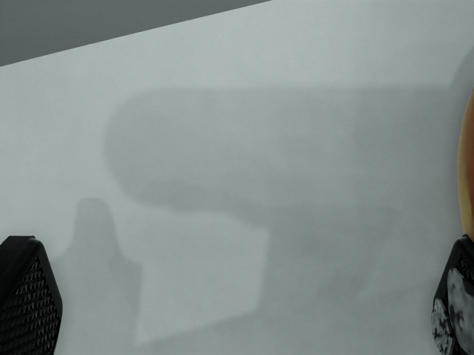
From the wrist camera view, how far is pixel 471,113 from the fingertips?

Roughly 1.9in

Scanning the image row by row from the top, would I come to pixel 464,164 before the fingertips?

Yes

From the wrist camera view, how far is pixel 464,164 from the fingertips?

Roughly 1.7in

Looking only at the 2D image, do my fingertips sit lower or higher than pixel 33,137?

Lower

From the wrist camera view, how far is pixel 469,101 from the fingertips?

Roughly 2.0in

